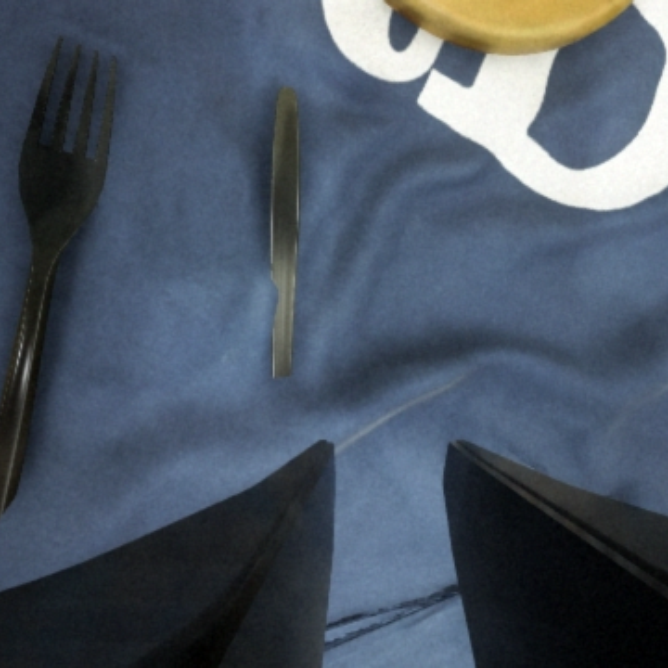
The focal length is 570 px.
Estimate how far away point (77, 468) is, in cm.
18.4
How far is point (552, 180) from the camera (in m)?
0.231
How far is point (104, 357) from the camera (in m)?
0.187
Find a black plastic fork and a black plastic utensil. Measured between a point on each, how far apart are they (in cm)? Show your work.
Black plastic fork: pixel (64, 206), depth ≈ 17.3 cm
Black plastic utensil: pixel (292, 201), depth ≈ 18.9 cm
Difference in the image plane ≈ 6.8 cm
Depth difference = 18.9 - 17.3 = 1.6 cm
Total distance = sqrt(difference in the image plane^2 + depth difference^2) = sqrt(6.8^2 + 1.6^2) = 7.0 cm
